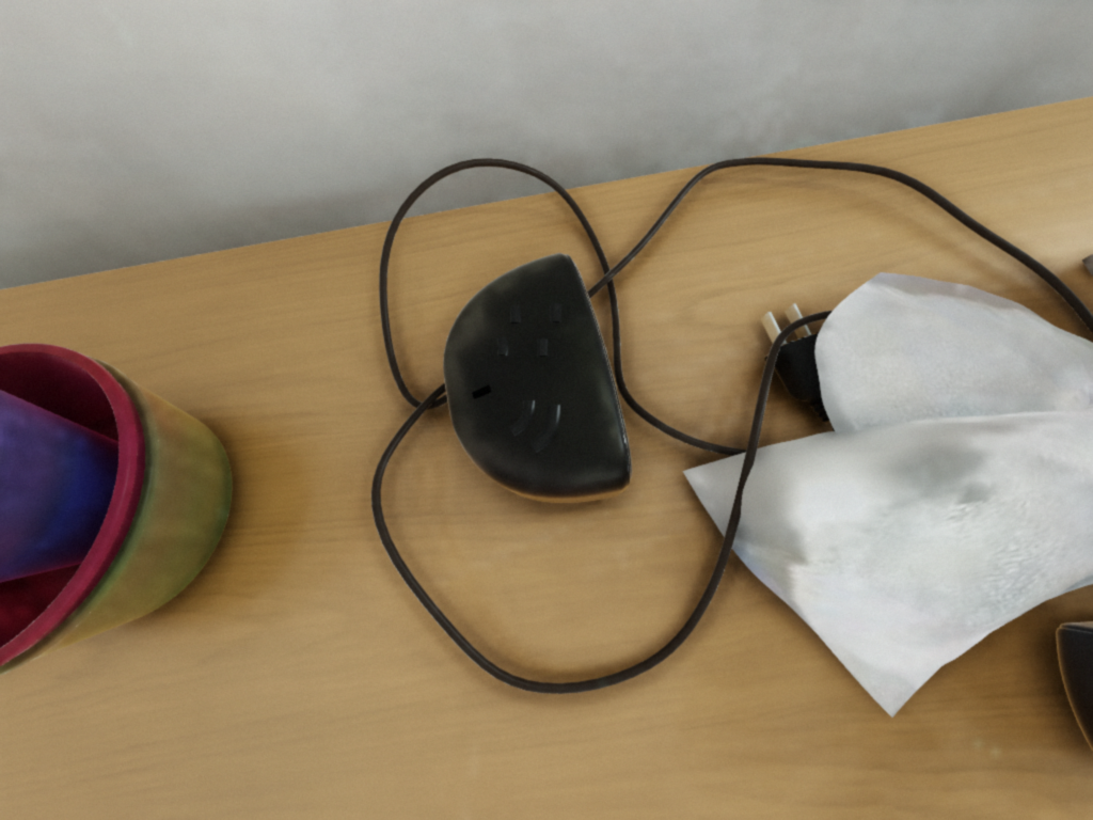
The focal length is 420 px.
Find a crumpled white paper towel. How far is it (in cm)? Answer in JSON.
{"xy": [909, 522], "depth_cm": 12.1}
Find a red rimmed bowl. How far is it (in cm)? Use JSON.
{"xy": [202, 488], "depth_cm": 17.5}
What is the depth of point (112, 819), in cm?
16.3
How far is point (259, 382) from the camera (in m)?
0.213
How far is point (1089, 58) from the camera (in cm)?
23.4
